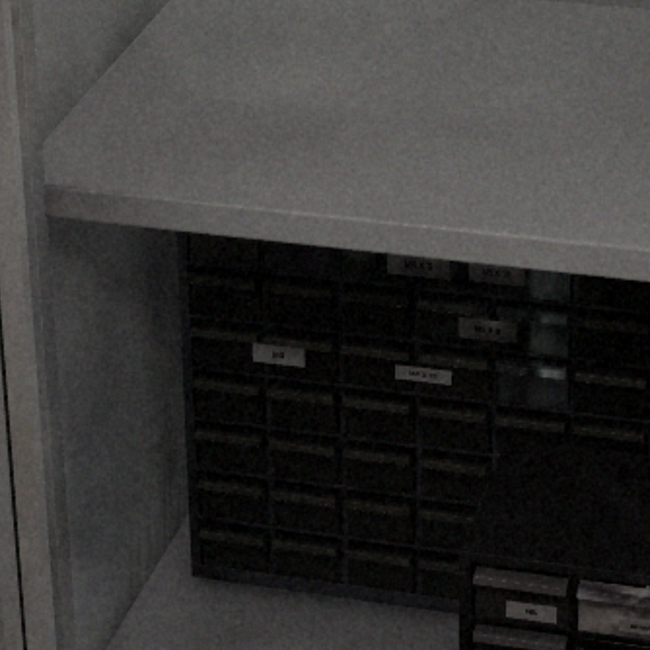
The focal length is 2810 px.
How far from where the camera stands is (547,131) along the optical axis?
1.92m

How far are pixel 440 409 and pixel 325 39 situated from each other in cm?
29.1

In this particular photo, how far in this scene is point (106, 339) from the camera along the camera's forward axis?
2099mm

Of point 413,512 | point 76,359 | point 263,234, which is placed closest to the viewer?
point 263,234

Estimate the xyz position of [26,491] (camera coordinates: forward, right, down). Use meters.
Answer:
(1.849, -0.196, 0.109)

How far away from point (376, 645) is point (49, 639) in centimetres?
34.7

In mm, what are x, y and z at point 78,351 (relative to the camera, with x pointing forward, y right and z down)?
(2042, -179, 19)

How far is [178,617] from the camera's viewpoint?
221.4 centimetres

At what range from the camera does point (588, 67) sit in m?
2.02

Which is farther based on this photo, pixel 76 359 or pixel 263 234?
pixel 76 359

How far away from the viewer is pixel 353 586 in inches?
87.60

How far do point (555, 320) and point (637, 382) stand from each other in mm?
75

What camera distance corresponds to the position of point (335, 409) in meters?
2.15

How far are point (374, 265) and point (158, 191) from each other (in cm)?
28.7

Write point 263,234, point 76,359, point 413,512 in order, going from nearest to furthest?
point 263,234 → point 76,359 → point 413,512

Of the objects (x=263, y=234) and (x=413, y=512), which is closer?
(x=263, y=234)

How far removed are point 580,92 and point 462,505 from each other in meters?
0.41

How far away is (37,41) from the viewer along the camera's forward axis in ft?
6.20

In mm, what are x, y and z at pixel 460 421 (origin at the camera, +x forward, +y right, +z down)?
(2127, 102, 73)

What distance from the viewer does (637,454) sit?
6.642 ft

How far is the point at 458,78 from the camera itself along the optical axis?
2.00m

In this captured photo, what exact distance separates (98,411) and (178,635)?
207mm
